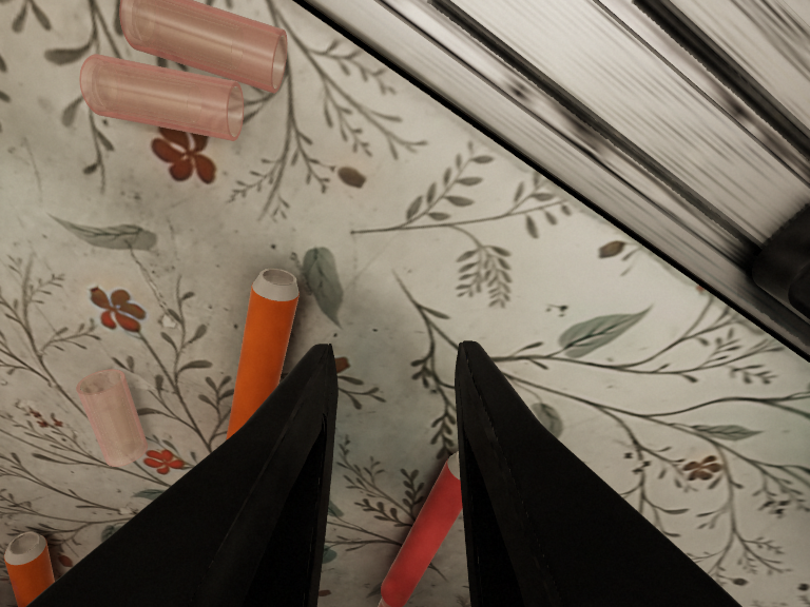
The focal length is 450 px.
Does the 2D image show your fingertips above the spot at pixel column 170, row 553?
yes

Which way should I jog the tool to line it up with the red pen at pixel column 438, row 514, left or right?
right

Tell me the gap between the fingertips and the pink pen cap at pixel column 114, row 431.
12.7 cm

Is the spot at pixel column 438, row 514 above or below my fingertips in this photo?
below

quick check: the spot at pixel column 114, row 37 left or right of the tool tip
left

